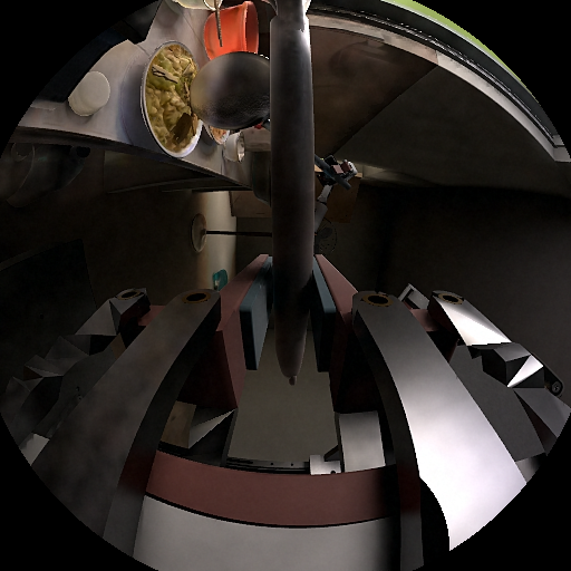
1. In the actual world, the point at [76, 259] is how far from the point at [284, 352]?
591 millimeters
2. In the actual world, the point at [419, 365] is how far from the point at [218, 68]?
290 millimeters
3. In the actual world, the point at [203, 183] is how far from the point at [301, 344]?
1431 millimeters
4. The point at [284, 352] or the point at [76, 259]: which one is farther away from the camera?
The point at [76, 259]
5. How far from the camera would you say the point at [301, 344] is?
103 millimeters
